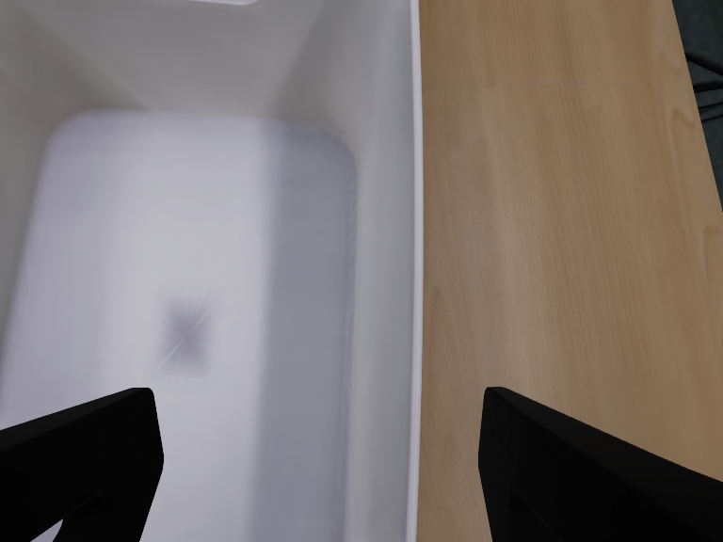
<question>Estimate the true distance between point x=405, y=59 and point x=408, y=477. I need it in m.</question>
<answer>Close to 0.104 m.</answer>
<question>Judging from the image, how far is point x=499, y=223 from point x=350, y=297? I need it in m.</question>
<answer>Straight line: 0.096 m.</answer>
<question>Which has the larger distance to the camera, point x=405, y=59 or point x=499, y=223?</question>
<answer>I think point x=499, y=223.</answer>
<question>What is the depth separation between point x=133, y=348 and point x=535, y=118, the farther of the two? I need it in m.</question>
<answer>0.051 m behind.</answer>
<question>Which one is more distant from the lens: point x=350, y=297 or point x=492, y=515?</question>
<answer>Point x=350, y=297 sits farther back.</answer>
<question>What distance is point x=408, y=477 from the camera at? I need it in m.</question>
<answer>Maybe 0.099 m.</answer>
